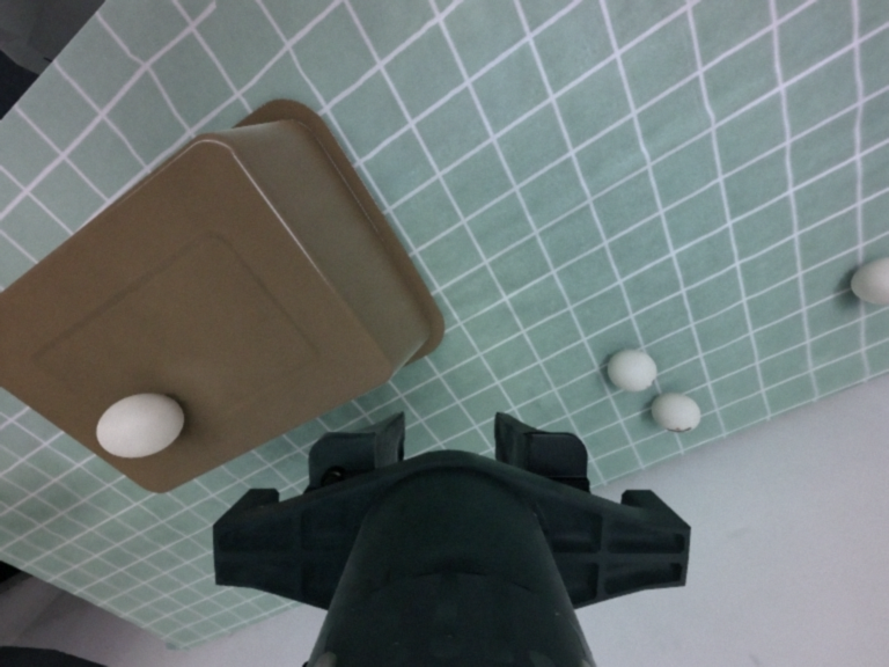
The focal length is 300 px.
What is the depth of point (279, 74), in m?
0.212
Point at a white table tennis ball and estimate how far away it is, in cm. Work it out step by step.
Location: (139, 430)
Endpoints: (140, 393), (140, 457)
Size in the image = 457 - 393 = 64 px
Real size: about 3.9 cm
Distance = focal length * real size / size in the image = 300 * 3.9 / 64 = 18.3 cm
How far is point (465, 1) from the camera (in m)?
0.197
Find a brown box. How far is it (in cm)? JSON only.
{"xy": [232, 312], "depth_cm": 18.8}
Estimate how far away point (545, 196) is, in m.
0.245
